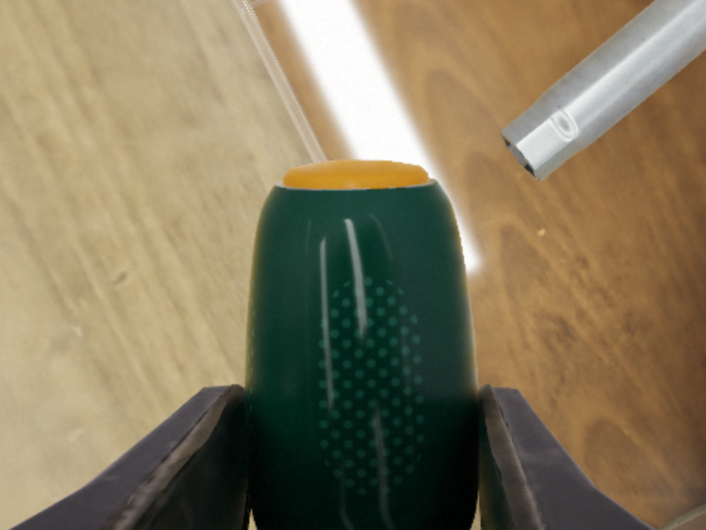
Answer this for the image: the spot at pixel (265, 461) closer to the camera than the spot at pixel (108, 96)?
Yes.
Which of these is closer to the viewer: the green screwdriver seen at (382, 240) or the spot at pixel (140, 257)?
The green screwdriver seen at (382, 240) sits closer.
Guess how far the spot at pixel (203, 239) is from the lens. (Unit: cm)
Roughly 36.0 cm from the viewpoint.
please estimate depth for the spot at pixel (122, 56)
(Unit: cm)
Estimated at 35.7 cm.
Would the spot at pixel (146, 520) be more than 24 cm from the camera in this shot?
No.
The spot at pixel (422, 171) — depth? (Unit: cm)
Close to 13.5 cm.
